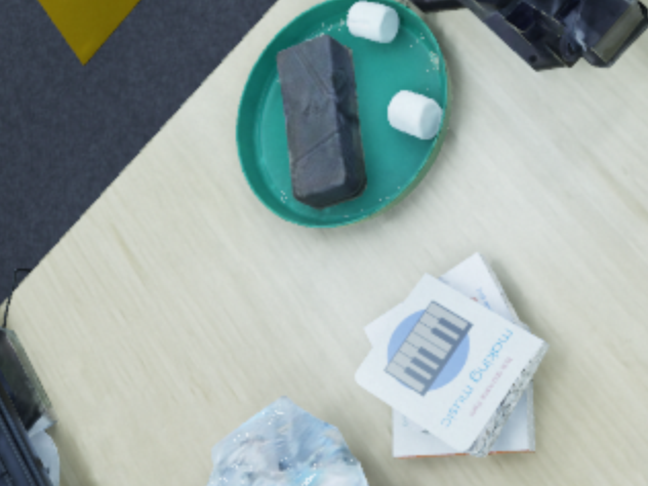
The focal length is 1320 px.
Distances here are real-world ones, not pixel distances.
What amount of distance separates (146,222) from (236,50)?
163mm

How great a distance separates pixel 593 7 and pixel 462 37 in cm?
18.9

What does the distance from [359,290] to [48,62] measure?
4.752 feet

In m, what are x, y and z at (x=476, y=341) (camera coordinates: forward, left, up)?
(0.881, -0.101, -0.065)

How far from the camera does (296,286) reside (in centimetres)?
102.0

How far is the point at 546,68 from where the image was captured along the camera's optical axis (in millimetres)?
947

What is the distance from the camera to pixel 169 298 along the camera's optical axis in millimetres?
1082

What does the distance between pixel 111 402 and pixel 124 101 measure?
45.96 inches

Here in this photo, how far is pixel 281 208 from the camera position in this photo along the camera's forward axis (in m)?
1.028

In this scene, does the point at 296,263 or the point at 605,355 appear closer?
the point at 605,355

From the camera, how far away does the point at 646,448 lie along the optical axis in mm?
855

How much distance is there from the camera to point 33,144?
227.5 cm

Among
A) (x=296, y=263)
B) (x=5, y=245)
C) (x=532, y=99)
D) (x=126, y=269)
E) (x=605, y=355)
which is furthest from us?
(x=5, y=245)

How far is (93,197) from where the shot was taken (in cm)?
217.5

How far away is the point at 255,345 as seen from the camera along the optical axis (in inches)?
40.45

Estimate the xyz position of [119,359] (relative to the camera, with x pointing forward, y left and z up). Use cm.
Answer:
(109.4, 17.0, -9.7)

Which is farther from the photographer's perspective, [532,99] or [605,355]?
[532,99]
